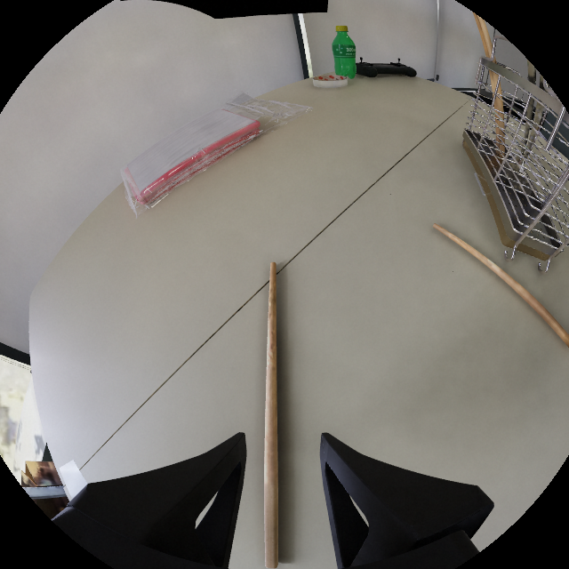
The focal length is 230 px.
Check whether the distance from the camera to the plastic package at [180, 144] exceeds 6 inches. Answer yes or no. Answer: Yes
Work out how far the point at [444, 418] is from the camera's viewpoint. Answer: 4.2 inches
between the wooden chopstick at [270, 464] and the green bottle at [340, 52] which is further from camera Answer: The green bottle
